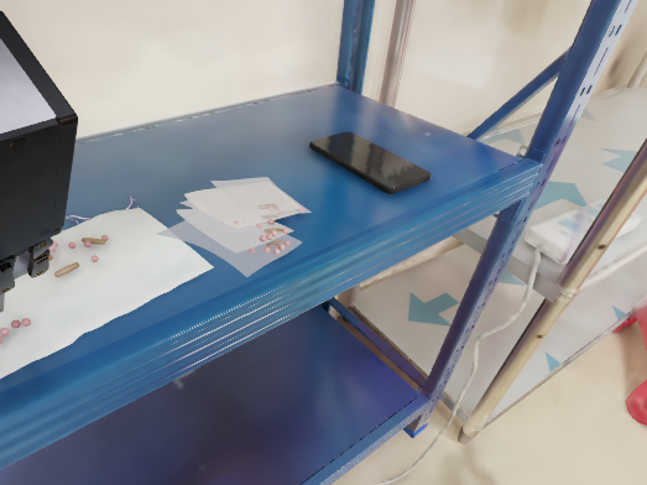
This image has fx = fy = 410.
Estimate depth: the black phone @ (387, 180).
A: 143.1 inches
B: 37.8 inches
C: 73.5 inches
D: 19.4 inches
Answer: D
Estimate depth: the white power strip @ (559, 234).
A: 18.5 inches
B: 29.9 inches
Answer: B
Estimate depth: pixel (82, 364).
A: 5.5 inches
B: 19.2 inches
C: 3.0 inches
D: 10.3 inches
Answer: D
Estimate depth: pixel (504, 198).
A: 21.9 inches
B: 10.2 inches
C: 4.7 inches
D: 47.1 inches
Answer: A
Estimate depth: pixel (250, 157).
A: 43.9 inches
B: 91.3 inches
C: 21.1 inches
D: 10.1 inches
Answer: C
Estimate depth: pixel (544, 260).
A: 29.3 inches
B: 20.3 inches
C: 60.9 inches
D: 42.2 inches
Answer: A
